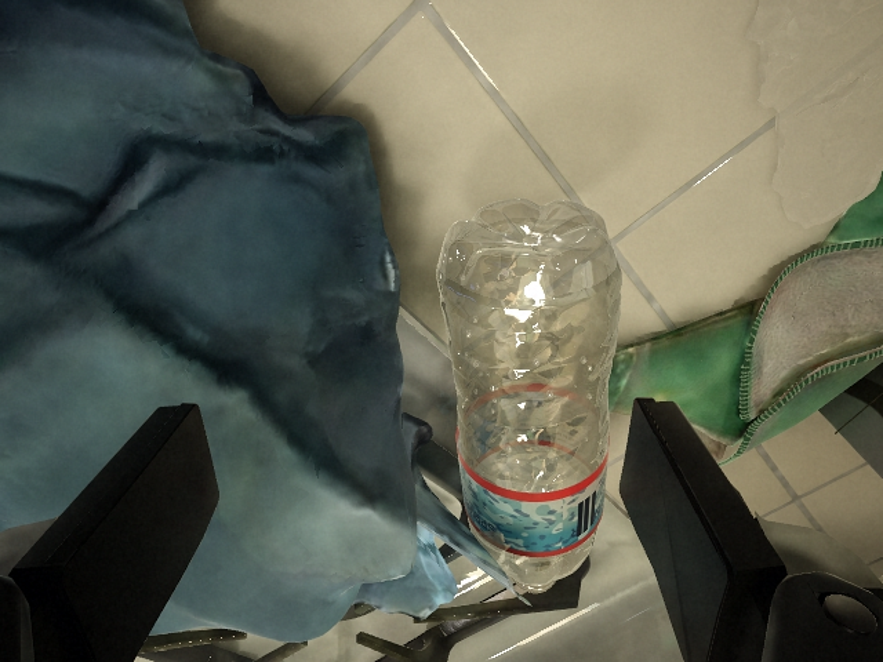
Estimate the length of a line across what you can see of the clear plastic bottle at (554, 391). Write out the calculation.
True span ≈ 5.5 cm
Edge pixels: (458, 403), (608, 385)
Apparent span = √((608 − 458)² + (403 − 385)²) = 151 px
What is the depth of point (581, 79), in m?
0.186
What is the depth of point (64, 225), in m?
0.164
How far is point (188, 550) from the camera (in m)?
0.091
